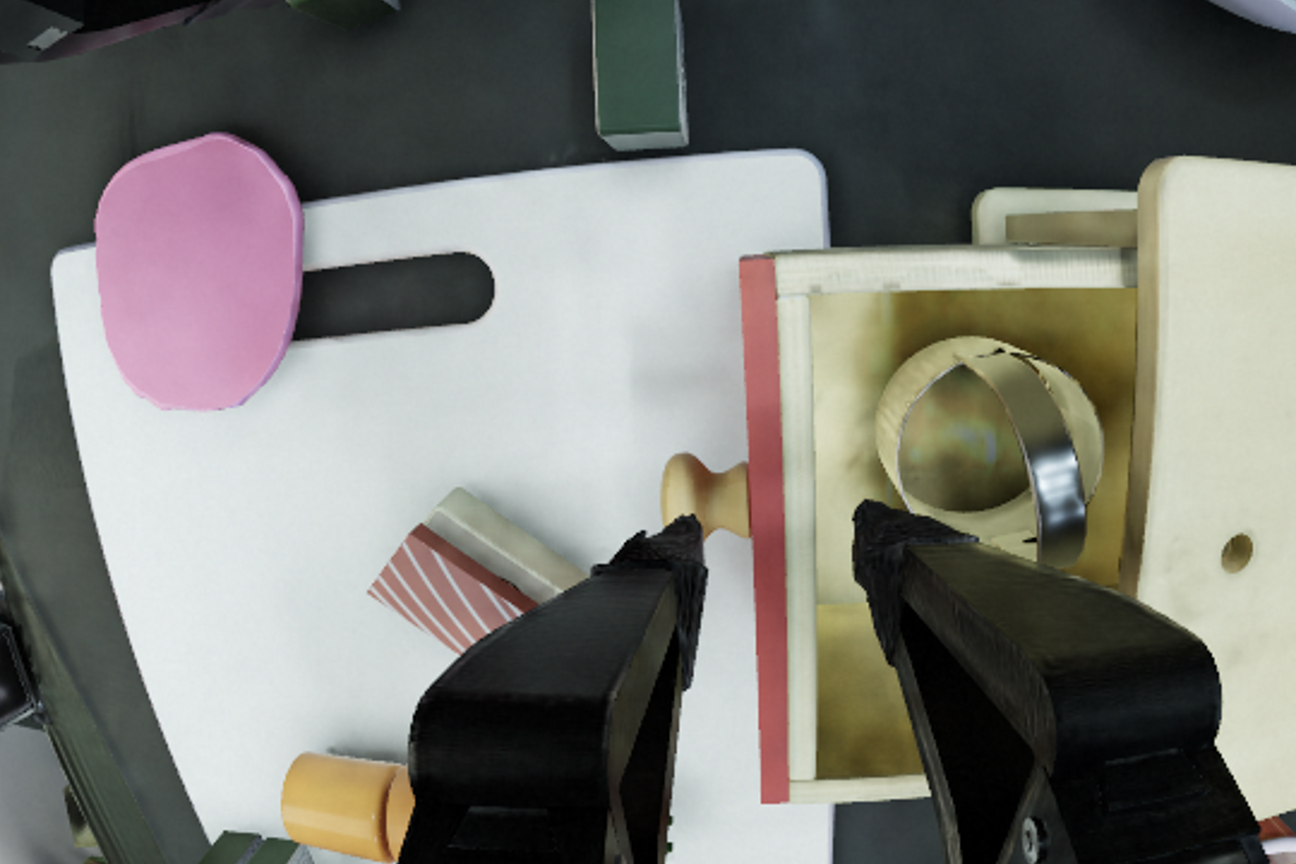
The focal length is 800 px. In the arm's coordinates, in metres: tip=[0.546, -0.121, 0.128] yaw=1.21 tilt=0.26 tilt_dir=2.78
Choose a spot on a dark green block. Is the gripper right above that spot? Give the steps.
Dark green block: at (654, 32)
Where the gripper would land: (753, 417)
Error right in the image ≈ -0.019 m
Error up in the image ≈ 0.105 m
Image right, in the arm's axes = (cos(yaw), sin(yaw)) = (cos(1.21), sin(1.21)) = (0.353, 0.936)
Image up, in the arm's axes = (-sin(yaw), cos(yaw)) = (-0.936, 0.353)
Move = error right * image right + error up * image up = -0.019 * (0.353, 0.936) + 0.105 * (-0.936, 0.353) = (-0.105, 0.019) m
Goal = tip + move = (0.546, -0.121) + (-0.105, 0.019) = (0.441, -0.102) m
Length of the move = sqrt((-0.105)^2 + 0.019^2) = 0.107 m
Lined up (within 0.02 m)? 0.107 >= 0.02, so no
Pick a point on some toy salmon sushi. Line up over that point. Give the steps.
Toy salmon sushi: at (442, 574)
Where the gripper would land: (753, 417)
Error right in the image ≈ -0.089 m
Error up in the image ≈ -0.033 m
Image right, in the arm's axes = (cos(yaw), sin(yaw)) = (cos(1.21), sin(1.21)) = (0.353, 0.936)
Image up, in the arm's axes = (-sin(yaw), cos(yaw)) = (-0.936, 0.353)
Move = error right * image right + error up * image up = -0.089 * (0.353, 0.936) + (-0.033) * (-0.936, 0.353) = (-0.001, -0.095) m
Goal = tip + move = (0.546, -0.121) + (-0.001, -0.095) = (0.545, -0.216) m
Length of the move = sqrt((-0.001)^2 + (-0.095)^2) = 0.095 m
Lined up to begin with (within 0.02 m)? 0.095 >= 0.02, so no
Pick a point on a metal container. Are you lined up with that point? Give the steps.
Metal container: at (1054, 510)
Where the gripper would land: (753, 417)
Error right in the image ≈ 0.060 m
Error up in the image ≈ -0.005 m
Image right, in the arm's axes = (cos(yaw), sin(yaw)) = (cos(1.21), sin(1.21)) = (0.353, 0.936)
Image up, in the arm's axes = (-sin(yaw), cos(yaw)) = (-0.936, 0.353)
Move = error right * image right + error up * image up = 0.060 * (0.353, 0.936) + (-0.005) * (-0.936, 0.353) = (0.026, 0.054) m
Goal = tip + move = (0.546, -0.121) + (0.026, 0.054) = (0.572, -0.067) m
Length of the move = sqrt(0.026^2 + 0.054^2) = 0.060 m
Lined up (within 0.02 m)? 0.060 >= 0.02, so no
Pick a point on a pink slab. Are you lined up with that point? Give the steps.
Pink slab: at (195, 318)
Where the gripper would land: (753, 417)
Error right in the image ≈ -0.177 m
Error up in the image ≈ 0.047 m
Image right, in the arm's axes = (cos(yaw), sin(yaw)) = (cos(1.21), sin(1.21)) = (0.353, 0.936)
Image up, in the arm's axes = (-sin(yaw), cos(yaw)) = (-0.936, 0.353)
Move = error right * image right + error up * image up = -0.177 * (0.353, 0.936) + 0.047 * (-0.936, 0.353) = (-0.106, -0.149) m
Goal = tip + move = (0.546, -0.121) + (-0.106, -0.149) = (0.440, -0.270) m
Length of the move = sqrt((-0.106)^2 + (-0.149)^2) = 0.183 m
Lined up (within 0.02 m)? 0.183 >= 0.02, so no
